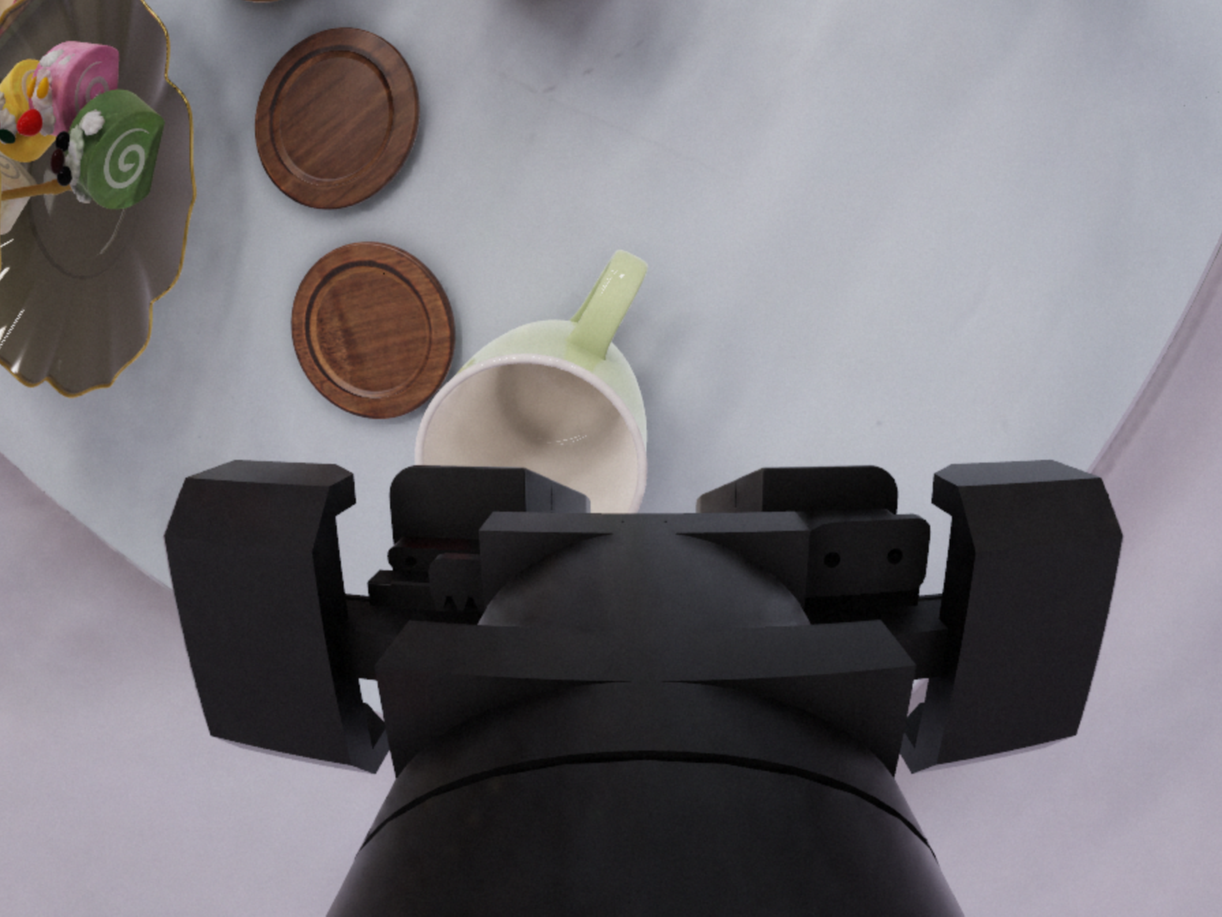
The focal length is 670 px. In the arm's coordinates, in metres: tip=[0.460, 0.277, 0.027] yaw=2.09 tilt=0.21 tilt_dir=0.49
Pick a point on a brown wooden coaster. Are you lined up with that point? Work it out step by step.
Brown wooden coaster: pixel (344, 303)
Where the gripper would land: (643, 474)
Gap right in the picture ~ -0.150 m
Gap up in the picture ~ 0.043 m
Picture right, in the arm's axes = (cos(yaw), sin(yaw)) = (cos(2.09), sin(2.09)) = (-0.496, 0.868)
Picture up, in the arm's axes = (-sin(yaw), cos(yaw)) = (-0.868, -0.496)
Move = gap right * picture right + gap up * picture up = -0.150 * (-0.496, 0.868) + 0.043 * (-0.868, -0.496) = (0.037, -0.152) m
Target = tip + move = (0.460, 0.277) + (0.037, -0.152) = (0.497, 0.125) m
Length of the move = sqrt(0.037**2 + (-0.152)**2) = 0.156 m
Lined up (within 0.02 m)? 0.156 >= 0.02, so no
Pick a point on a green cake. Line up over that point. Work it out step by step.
Green cake: pixel (96, 156)
Where the gripper would land: (643, 474)
Gap right in the picture ~ -0.268 m
Gap up in the picture ~ 0.134 m
Picture right, in the arm's axes = (cos(yaw), sin(yaw)) = (cos(2.09), sin(2.09)) = (-0.496, 0.868)
Picture up, in the arm's axes = (-sin(yaw), cos(yaw)) = (-0.868, -0.496)
Move = gap right * picture right + gap up * picture up = -0.268 * (-0.496, 0.868) + 0.134 * (-0.868, -0.496) = (0.017, -0.299) m
Target = tip + move = (0.460, 0.277) + (0.017, -0.299) = (0.477, -0.022) m
Length of the move = sqrt(0.017**2 + (-0.299)**2) = 0.299 m
Lined up already (within 0.02 m)? 0.299 >= 0.02, so no
